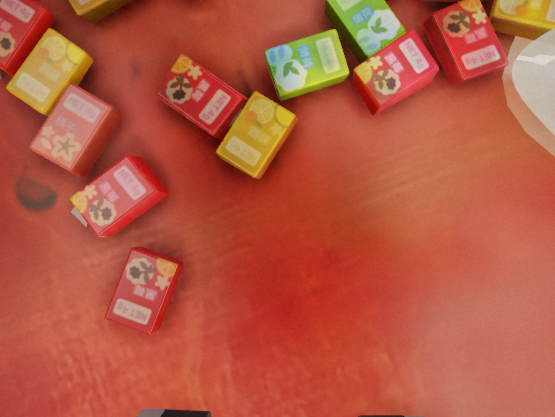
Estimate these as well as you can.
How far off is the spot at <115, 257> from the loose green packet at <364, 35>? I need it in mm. approximately 114 mm
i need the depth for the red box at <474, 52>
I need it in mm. approximately 115 mm
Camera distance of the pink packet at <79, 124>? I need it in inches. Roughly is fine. approximately 5 in
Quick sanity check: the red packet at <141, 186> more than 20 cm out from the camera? nope
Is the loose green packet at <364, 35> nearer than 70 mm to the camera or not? nope
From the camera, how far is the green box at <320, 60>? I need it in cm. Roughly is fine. approximately 12 cm
